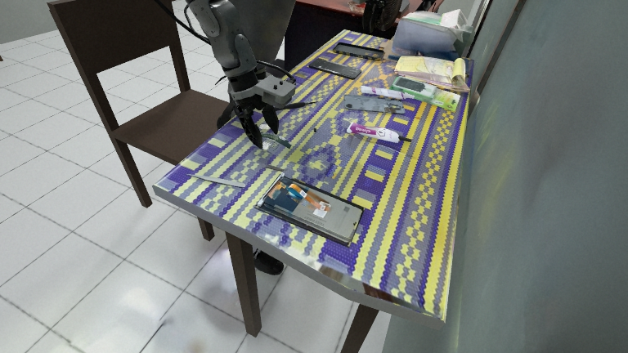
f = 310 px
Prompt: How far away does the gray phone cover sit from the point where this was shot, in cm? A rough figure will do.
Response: The depth of the gray phone cover is 82 cm.

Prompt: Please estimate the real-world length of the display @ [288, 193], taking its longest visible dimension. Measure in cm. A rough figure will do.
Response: Judging from the image, the display @ [288, 193] is about 16 cm long.

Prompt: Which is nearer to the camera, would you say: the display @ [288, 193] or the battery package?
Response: Out of the display @ [288, 193] and the battery package, closest to the camera is the display.

